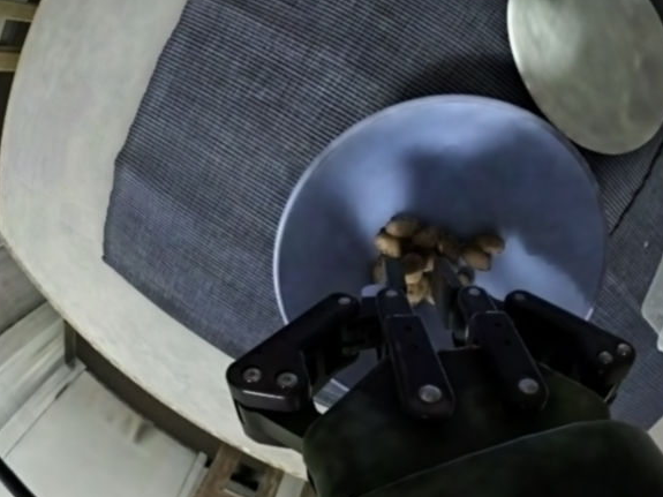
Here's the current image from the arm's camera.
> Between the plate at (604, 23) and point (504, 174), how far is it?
13.5 cm
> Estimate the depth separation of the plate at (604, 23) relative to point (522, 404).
5.4 cm
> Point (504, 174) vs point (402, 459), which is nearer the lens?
point (402, 459)
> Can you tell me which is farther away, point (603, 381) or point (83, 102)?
point (83, 102)
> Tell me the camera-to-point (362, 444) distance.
6.2 cm
